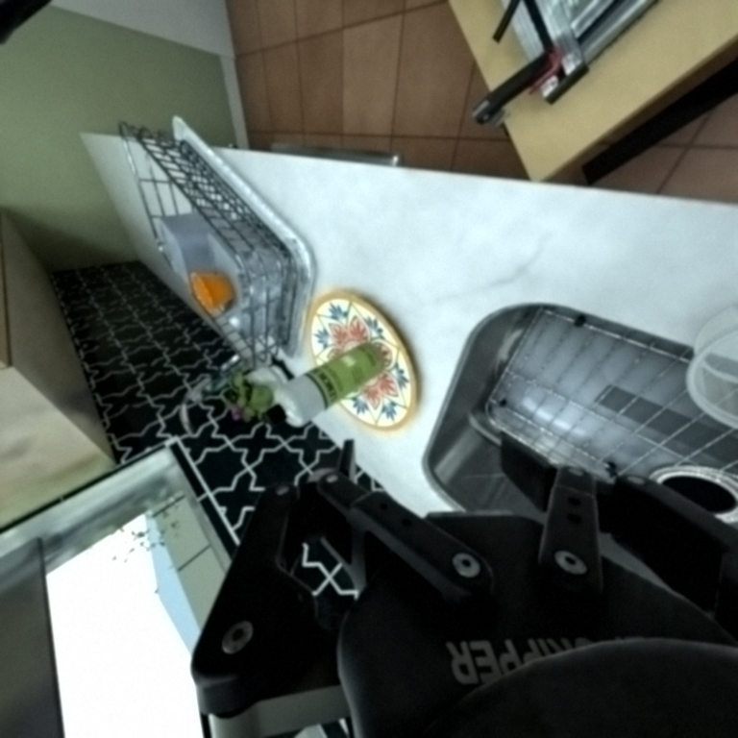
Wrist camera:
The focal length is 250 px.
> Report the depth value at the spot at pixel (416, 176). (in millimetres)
I'd say 269 millimetres.
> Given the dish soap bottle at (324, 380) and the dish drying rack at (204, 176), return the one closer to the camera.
The dish soap bottle is closer to the camera.
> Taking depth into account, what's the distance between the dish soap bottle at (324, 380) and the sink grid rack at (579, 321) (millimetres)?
~423 millimetres
